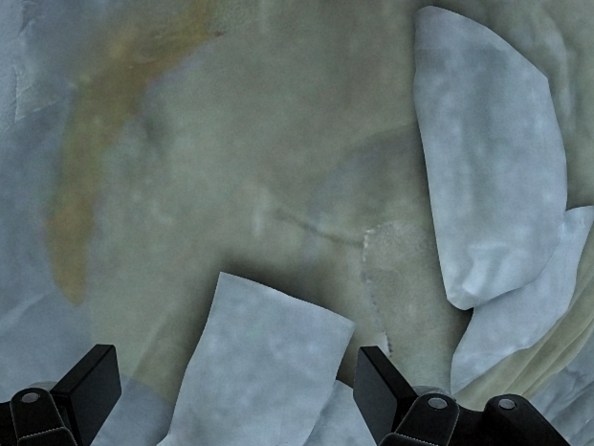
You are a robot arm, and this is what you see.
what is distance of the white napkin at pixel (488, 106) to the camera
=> Roughly 4.6 inches.
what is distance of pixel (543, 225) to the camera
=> Roughly 4.8 inches.
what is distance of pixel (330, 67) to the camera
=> Roughly 4.8 inches.
